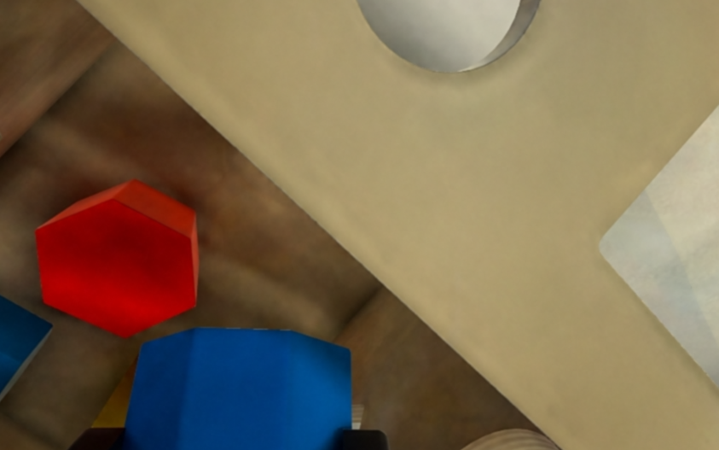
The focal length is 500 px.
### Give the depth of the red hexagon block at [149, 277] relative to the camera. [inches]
Roughly 4.9 in

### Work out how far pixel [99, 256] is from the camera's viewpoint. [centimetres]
Roughly 12.0 cm

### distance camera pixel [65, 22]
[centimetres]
Roughly 10.1 cm

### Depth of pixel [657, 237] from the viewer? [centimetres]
Roughly 17.0 cm

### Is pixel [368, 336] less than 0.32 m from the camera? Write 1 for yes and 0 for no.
1

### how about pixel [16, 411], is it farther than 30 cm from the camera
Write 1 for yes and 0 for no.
0

